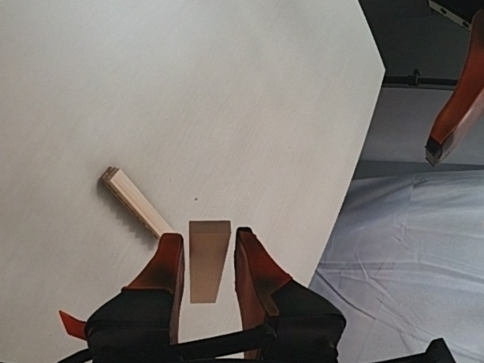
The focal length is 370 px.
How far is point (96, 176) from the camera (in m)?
0.376
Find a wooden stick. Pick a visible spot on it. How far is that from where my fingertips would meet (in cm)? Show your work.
Where the fingertips would meet: pixel (207, 248), depth ~ 16.8 cm
Wooden stick: pixel (205, 267), depth ~ 17.6 cm
Ahead = object depth - fingertip depth = 17.6 - 16.8 = 0.8 cm
Right of the fingertips ~ -0.1 cm
Down from the fingertips ~ 1.1 cm
Distance = sqrt(ahead**2 + right**2 + down**2) = sqrt(0.8**2 + (-0.1)**2 + 1.1**2) = 1.4 cm
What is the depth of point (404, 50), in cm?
111.4
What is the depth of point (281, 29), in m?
0.568
